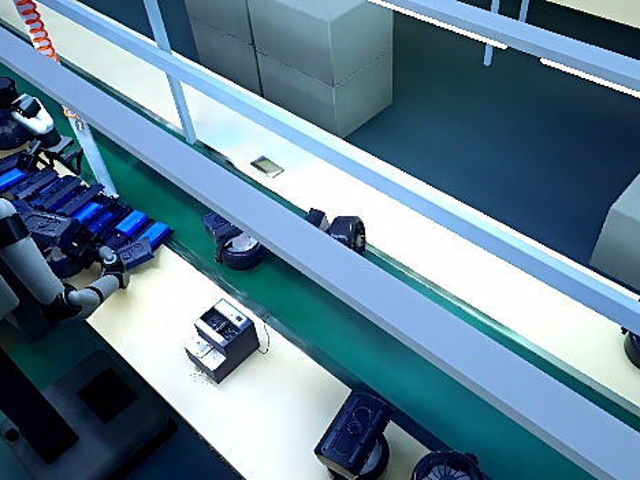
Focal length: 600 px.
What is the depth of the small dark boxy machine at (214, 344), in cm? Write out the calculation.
Real size ≈ 20.4 cm
Opposite edges: (194, 363), (246, 316)
Size in the image = √((246 - 194)² + (363 - 316)²) = 70 px
Distance from the camera = focal length × real size / size in the image = 600 × 20.4 / 70 = 174.9 cm
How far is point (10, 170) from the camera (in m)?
2.35
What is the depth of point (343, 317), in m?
1.78
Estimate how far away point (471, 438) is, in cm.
151.3
